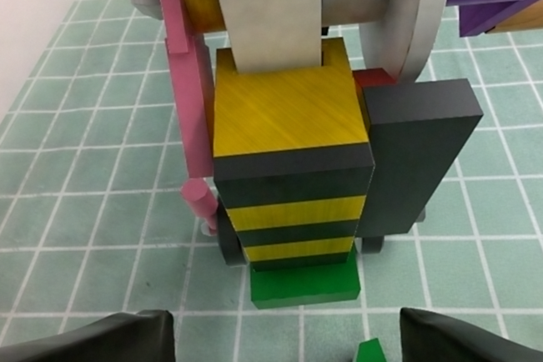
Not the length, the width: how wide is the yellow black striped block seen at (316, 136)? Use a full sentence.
The breadth of the yellow black striped block seen at (316, 136) is about 3 centimeters.
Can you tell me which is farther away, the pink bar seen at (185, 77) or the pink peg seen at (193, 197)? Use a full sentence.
Between the pink bar seen at (185, 77) and the pink peg seen at (193, 197), the greater distance from the camera belongs to the pink peg.
